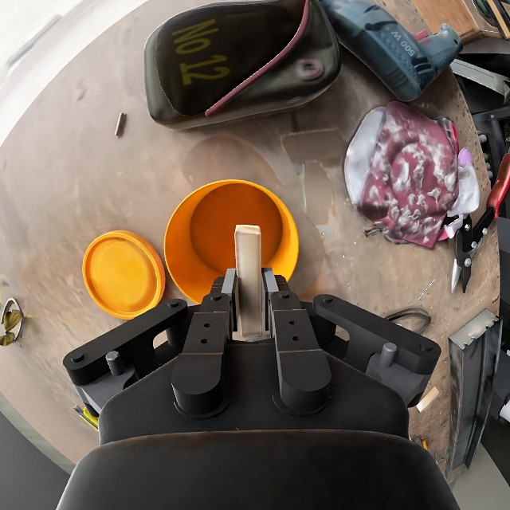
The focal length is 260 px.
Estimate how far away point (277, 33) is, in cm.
17.0
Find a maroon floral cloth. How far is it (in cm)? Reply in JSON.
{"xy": [407, 162], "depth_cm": 24.6}
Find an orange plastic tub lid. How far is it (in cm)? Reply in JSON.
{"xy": [129, 284], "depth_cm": 30.4}
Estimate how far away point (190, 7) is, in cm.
21.0
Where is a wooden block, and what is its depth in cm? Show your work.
Pixel: (248, 314)
Edge pixels: (247, 224), (248, 336)
Size in pixels = √((248 − 247)² + (336 − 224)²) = 112 px
True size ≈ 6.7 cm
Distance = focal length × true size / size in pixels = 260 × 6.7 / 112 = 15.6 cm
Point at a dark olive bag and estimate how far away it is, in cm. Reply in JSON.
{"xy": [291, 58], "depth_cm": 18.6}
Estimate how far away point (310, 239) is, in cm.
29.7
